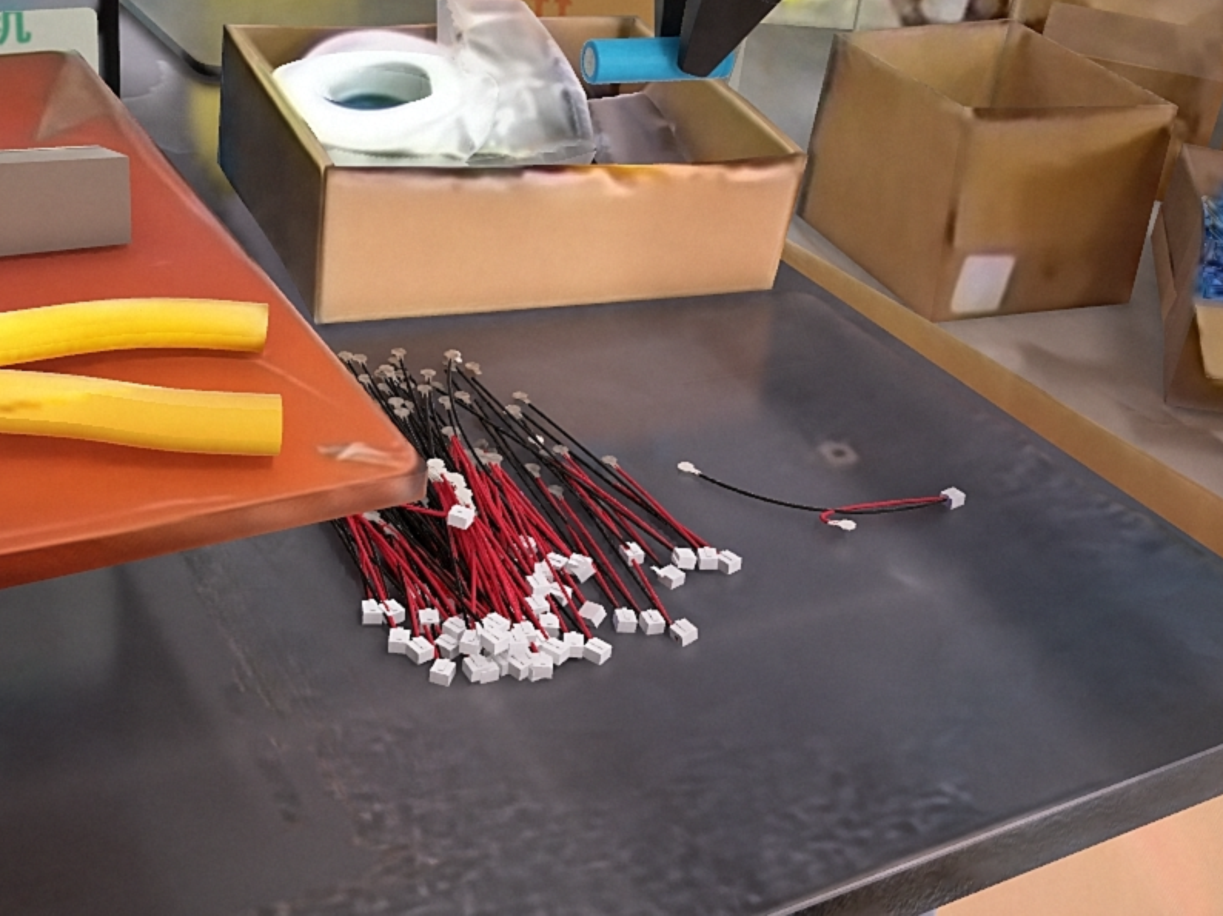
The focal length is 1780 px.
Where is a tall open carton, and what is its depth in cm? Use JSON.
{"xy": [954, 139], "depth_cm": 213.6}
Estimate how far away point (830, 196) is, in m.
2.391
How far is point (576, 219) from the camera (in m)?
0.564
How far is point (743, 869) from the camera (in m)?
0.368
